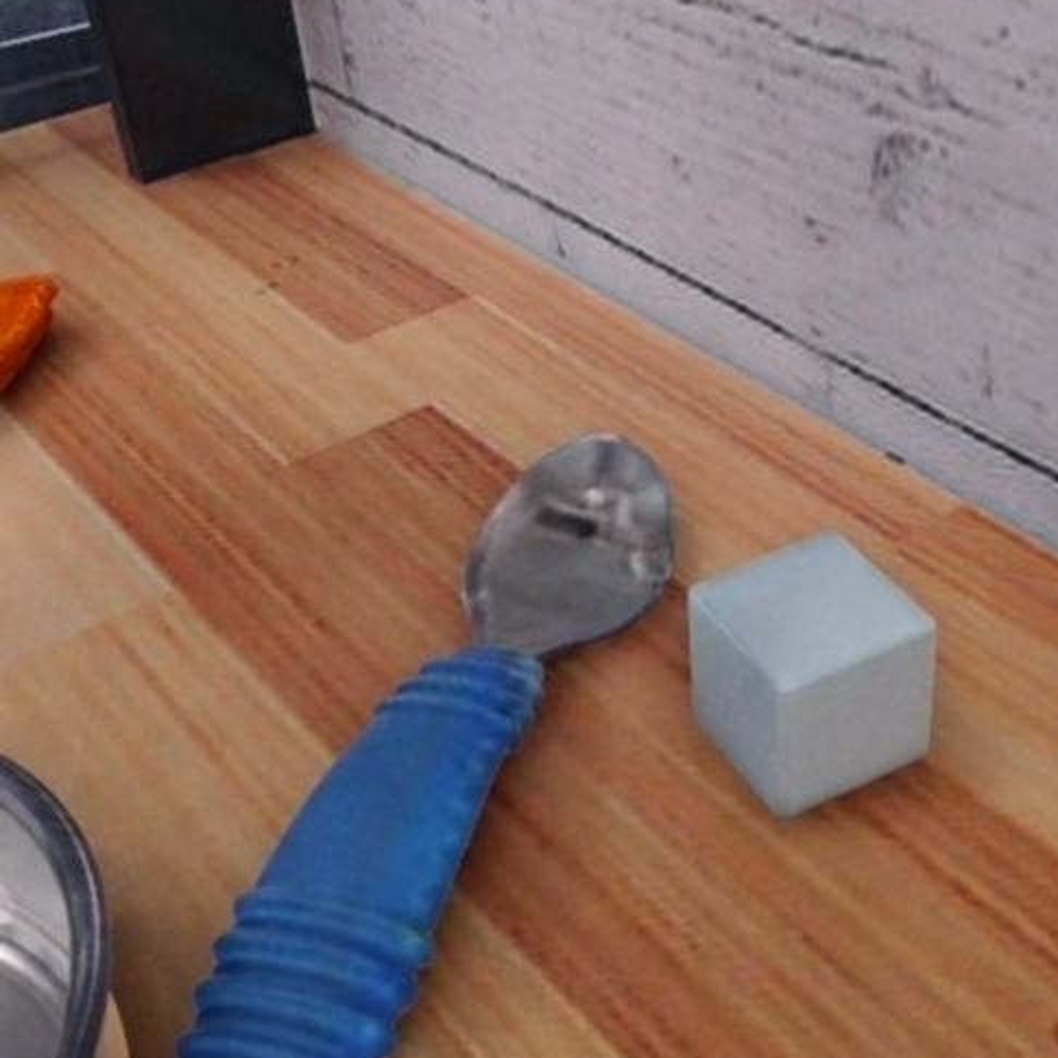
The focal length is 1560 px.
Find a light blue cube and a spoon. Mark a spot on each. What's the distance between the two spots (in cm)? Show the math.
Light blue cube: pixel (779, 690), depth ≈ 19.0 cm
Spoon: pixel (334, 908), depth ≈ 17.5 cm
Gap across the image ≈ 5.6 cm
Depth gap = 19.0 − 17.5 = 1.5 cm
Total distance = √(gap across the image² + depth gap²) = √(5.6² + 1.5²) = 5.8 cm
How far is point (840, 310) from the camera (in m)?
0.27
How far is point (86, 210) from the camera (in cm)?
36.9
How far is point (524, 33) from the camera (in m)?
0.31
